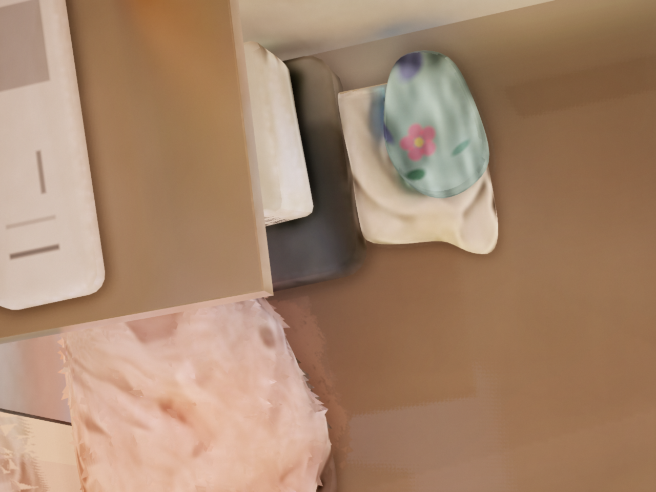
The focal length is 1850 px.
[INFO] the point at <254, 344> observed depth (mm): 1062
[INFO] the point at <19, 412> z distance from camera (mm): 1043
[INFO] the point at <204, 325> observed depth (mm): 1032
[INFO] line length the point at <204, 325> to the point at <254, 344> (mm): 42
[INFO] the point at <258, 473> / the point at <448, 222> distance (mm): 197
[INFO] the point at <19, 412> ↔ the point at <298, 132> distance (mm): 237
